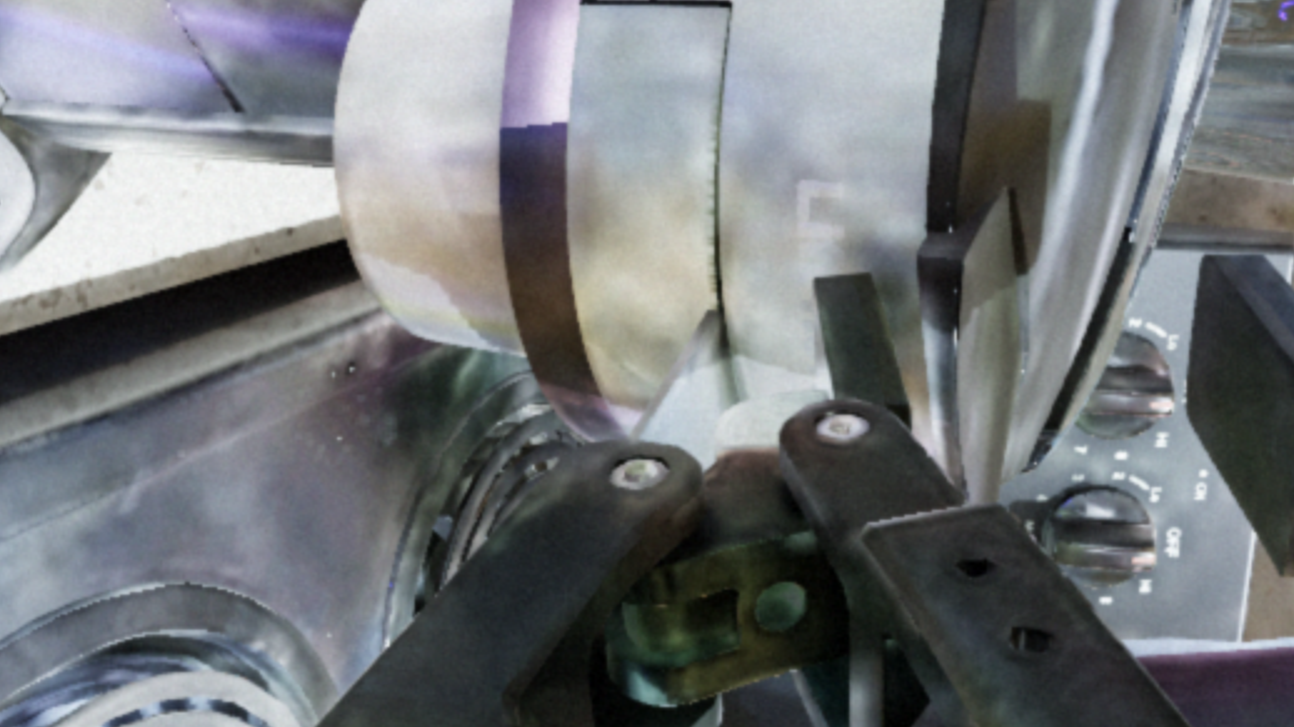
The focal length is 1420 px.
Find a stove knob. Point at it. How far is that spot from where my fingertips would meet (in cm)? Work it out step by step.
Where the fingertips would meet: at (1025, 337), depth ≈ 17.3 cm
Stove knob: at (1120, 543), depth ≈ 63.6 cm
Ahead = object depth - fingertip depth = 63.6 - 17.3 = 46.3 cm
Right of the fingertips ≈ 14.7 cm
Down from the fingertips ≈ 8.0 cm
Straight-line distance = √(ahead² + right² + down²) = √(46.3² + 14.7² + 8.0²) = 49.2 cm
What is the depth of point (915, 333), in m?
0.170
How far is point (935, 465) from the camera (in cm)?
11.9
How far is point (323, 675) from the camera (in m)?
0.487
